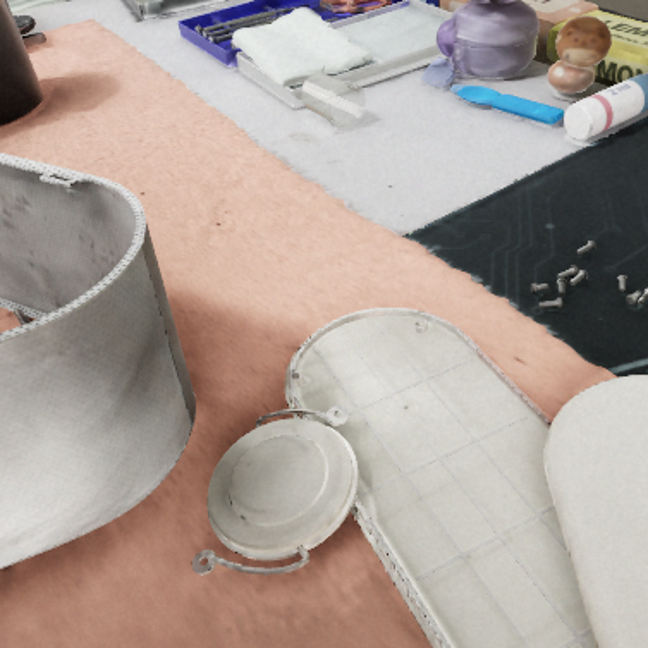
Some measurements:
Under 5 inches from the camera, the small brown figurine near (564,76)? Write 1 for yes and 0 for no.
0
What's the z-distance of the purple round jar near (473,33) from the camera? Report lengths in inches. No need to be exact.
roughly 13 inches
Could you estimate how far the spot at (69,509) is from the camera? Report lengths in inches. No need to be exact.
roughly 6 inches
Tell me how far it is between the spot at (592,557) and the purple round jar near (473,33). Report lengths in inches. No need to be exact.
roughly 11 inches
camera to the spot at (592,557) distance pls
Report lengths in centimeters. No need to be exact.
roughly 14 centimeters
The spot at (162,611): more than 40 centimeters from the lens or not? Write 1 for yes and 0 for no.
0
